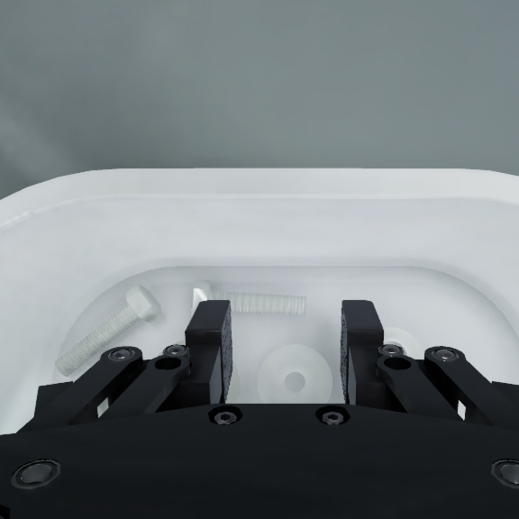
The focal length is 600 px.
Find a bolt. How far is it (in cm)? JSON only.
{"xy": [294, 306], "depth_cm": 16.7}
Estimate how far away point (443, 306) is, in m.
0.174
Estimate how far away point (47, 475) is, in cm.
7.4
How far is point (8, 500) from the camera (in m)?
0.070
